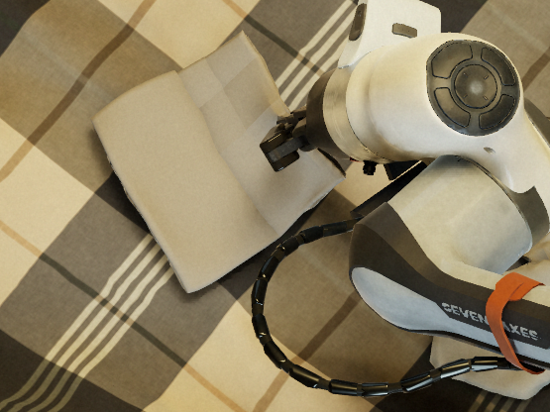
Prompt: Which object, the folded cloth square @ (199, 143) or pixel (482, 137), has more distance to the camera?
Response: folded cloth square @ (199, 143)

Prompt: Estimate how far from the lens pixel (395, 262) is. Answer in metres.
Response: 1.45

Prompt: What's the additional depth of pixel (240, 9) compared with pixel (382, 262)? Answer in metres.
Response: 0.45

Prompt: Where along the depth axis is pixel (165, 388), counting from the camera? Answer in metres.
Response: 1.81

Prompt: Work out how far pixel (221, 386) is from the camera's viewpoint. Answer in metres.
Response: 1.82

